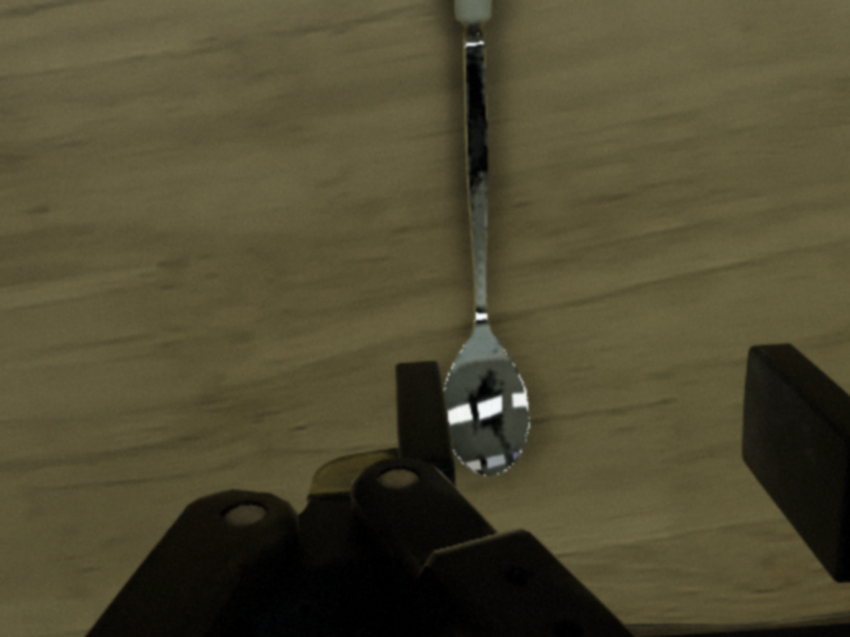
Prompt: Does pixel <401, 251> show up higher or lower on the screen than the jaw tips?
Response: higher

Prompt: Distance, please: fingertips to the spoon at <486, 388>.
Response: 3.9 inches

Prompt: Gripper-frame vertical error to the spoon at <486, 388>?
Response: 1.5 inches down

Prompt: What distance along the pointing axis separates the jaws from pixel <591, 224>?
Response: 3.8 inches

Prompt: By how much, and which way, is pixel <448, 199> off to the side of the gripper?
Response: 0.7 inches left

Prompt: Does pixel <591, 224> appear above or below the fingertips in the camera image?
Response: above

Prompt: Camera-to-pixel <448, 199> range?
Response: 10.1 inches

